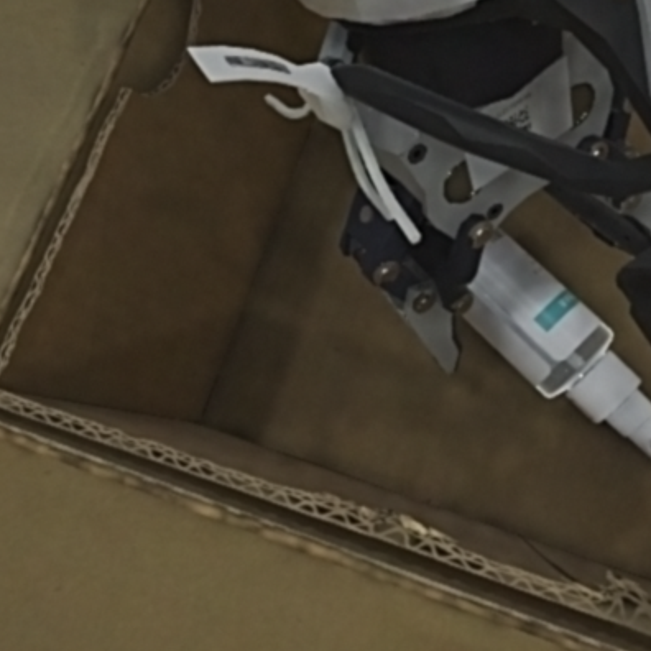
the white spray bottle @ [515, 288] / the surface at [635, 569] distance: 12.9 cm
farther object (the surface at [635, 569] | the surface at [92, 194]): the surface at [635, 569]
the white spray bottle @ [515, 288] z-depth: 26.9 cm
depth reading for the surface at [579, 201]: 25.3 cm
